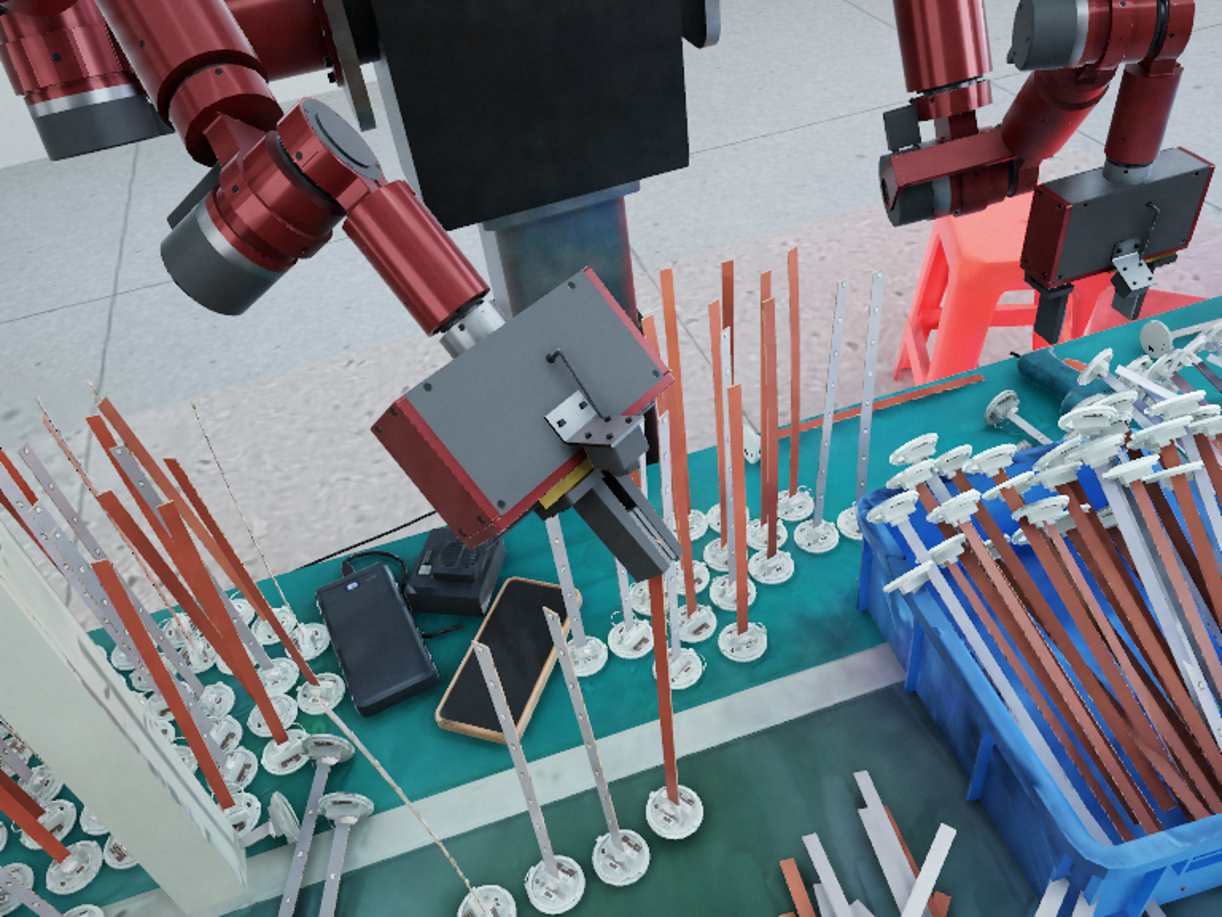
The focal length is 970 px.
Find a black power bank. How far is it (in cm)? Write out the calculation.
Location: (382, 682)
Edges: (336, 655), (414, 621)
Span in the image = √((414 − 336)² + (655 − 621)²) = 85 px
Physical span ≈ 7.4 cm
Depth = focal length × physical span / span in the image = 970 × 7.4 / 85 = 84.4 cm
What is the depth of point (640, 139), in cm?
99.3
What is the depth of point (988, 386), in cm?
107.4
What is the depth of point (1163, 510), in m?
0.757
